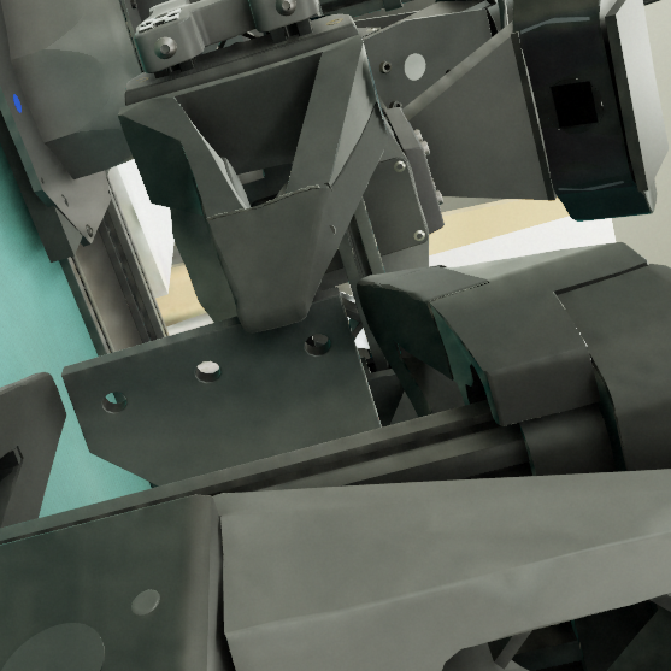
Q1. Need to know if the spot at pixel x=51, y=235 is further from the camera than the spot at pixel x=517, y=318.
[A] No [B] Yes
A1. B

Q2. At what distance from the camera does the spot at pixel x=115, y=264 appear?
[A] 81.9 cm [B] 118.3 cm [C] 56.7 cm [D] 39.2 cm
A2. A

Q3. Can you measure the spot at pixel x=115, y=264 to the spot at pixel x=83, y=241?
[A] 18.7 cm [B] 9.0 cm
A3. A

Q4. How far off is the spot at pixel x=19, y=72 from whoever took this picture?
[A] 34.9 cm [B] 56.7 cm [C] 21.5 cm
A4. B

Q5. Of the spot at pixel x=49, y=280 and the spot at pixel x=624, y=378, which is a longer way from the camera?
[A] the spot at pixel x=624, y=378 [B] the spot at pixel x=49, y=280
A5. B

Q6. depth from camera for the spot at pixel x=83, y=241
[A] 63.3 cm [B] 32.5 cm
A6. A

